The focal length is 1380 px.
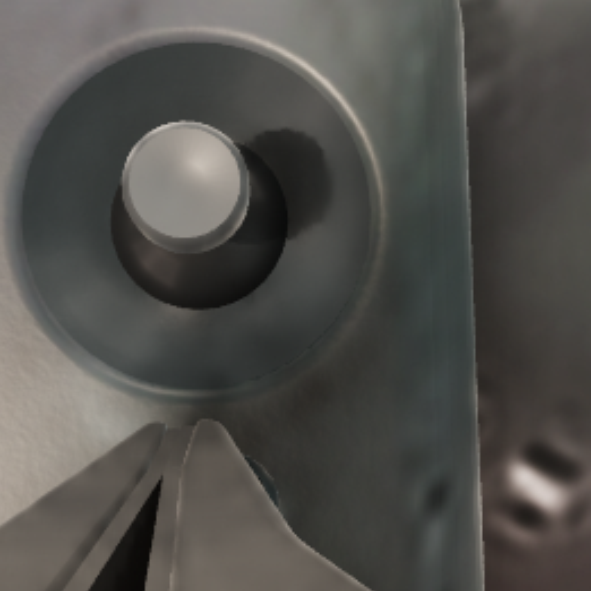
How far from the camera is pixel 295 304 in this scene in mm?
113

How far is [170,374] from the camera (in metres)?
0.110

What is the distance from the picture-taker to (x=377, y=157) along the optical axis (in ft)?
0.362

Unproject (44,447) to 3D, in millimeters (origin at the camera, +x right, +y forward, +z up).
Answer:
(-20, 108, -12)

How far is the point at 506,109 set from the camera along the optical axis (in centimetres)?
13.9

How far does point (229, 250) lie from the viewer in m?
0.111

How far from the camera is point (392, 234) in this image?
11.0 centimetres

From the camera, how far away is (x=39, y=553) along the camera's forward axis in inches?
2.40

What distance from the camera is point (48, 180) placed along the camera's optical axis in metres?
0.112

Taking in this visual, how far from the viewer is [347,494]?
0.109 metres

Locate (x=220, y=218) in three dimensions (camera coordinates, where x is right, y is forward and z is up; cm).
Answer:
(-0.5, 9.4, 0.5)

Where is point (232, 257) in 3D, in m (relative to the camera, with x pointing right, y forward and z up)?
(-0.005, 0.112, 0.003)
